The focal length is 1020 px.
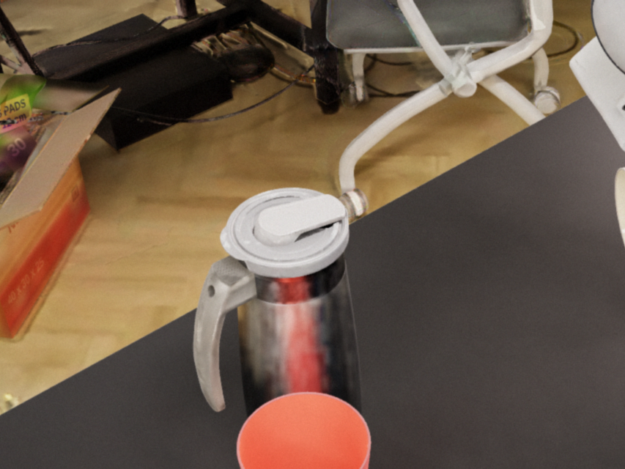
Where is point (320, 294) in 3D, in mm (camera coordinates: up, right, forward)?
(-41, 6, 707)

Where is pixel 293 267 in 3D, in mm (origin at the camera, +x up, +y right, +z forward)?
(-22, -13, 678)

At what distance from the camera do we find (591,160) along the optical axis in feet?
3.735

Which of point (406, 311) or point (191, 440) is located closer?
point (191, 440)

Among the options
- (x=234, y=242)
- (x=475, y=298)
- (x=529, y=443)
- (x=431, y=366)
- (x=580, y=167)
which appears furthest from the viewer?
(x=580, y=167)

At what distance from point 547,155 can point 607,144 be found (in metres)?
0.072

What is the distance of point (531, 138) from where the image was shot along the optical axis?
1.178 metres

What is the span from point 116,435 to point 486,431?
0.314 metres

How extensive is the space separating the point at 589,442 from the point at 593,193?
34.1 centimetres

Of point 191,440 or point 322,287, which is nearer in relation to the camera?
point 322,287

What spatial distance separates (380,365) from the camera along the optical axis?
3.016 ft

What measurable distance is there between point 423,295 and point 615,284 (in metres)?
0.186

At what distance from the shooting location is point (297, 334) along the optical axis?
72.0 centimetres

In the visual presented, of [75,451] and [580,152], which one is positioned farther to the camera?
[580,152]

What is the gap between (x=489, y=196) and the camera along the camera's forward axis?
1.099 m

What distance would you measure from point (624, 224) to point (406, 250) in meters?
0.244

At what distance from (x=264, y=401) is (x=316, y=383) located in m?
0.046

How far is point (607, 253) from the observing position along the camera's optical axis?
101.7cm

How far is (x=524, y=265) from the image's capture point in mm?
1011

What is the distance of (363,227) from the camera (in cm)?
107.1

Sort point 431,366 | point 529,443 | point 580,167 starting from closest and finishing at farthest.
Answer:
1. point 529,443
2. point 431,366
3. point 580,167

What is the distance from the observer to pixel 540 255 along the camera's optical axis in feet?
3.350

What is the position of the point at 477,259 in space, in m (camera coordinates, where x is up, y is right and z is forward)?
(-0.025, 0.165, 1.022)
